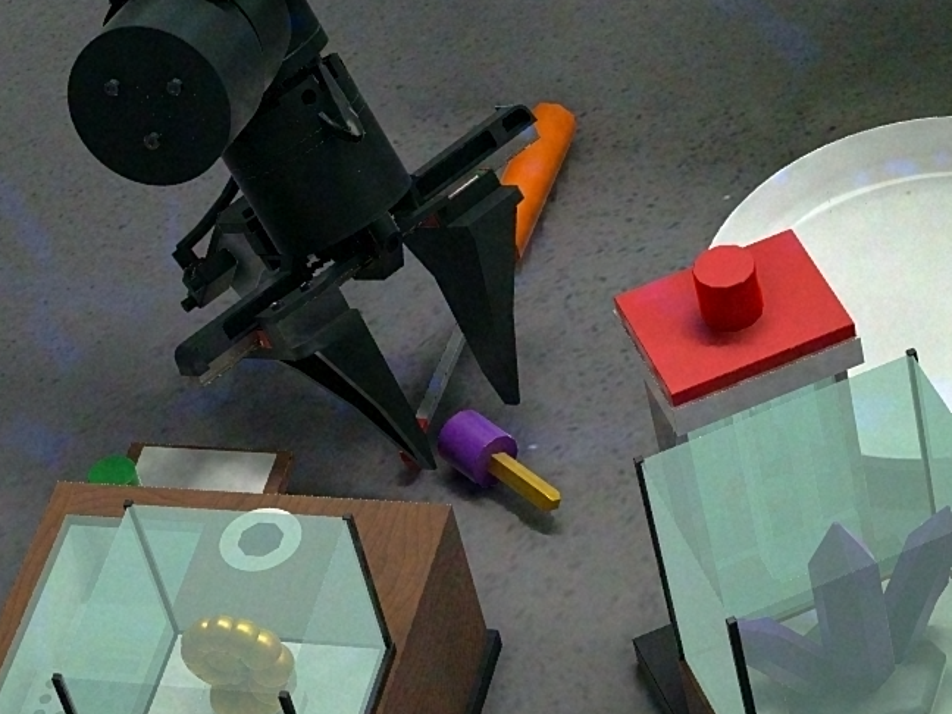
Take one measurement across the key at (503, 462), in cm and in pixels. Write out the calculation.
Actual size ≈ 1.9 cm
Opposite edges: (487, 486), (517, 444)
Apparent size = √((517 - 487)² + (486 - 444)²) = 52 px
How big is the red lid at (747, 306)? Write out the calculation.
Actual size ≈ 6.5 cm
Opposite edges: (639, 349), (823, 276)
Apparent size = √((823 - 639)² + (349 - 276)²) = 198 px
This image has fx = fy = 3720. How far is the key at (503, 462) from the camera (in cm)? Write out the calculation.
Distance = focal length · actual size / apparent size = 3720 · 1.9 / 52 = 135.9 cm
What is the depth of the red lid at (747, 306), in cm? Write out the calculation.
Distance = focal length · actual size / apparent size = 3720 · 6.5 / 198 = 122.1 cm
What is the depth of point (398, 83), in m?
1.608
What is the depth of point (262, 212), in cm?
137.8
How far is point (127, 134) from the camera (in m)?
1.305
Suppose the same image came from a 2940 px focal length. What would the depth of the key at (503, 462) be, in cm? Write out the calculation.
Distance = focal length · actual size / apparent size = 2940 · 1.9 / 52 = 107.4 cm
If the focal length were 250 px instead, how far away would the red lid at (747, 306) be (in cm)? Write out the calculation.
Distance = focal length · actual size / apparent size = 250 · 6.5 / 198 = 8.2 cm
